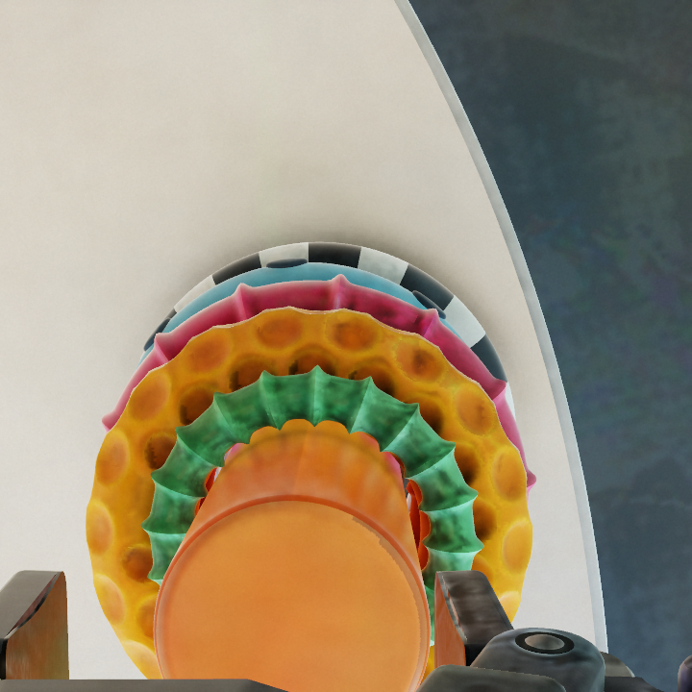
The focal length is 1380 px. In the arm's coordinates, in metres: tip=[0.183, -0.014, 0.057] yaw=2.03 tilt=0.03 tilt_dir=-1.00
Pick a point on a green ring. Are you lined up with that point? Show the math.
Green ring: at (342, 404)
Spot straight below the gripper: (253, 621)
Offset right in the image ≈ 0.012 m
Offset up in the image ≈ 0.023 m
Image right, in the arm's axes = (cos(yaw), sin(yaw)) = (cos(2.03), sin(2.03)) = (-0.443, 0.896)
Image up, in the arm's axes = (-sin(yaw), cos(yaw)) = (-0.896, -0.443)
Move = offset right × image right + offset up × image up = 0.012 × (-0.443, 0.896) + 0.023 × (-0.896, -0.443) = (-0.026, 0.001) m
Goal = tip + move = (0.183, -0.014) + (-0.026, 0.001) = (0.157, -0.013) m
Length of the move = √((-0.026)² + 0.001²) = 0.026 m
Lined up (within 0.02 m)? 0.026 ≥ 0.02, so no
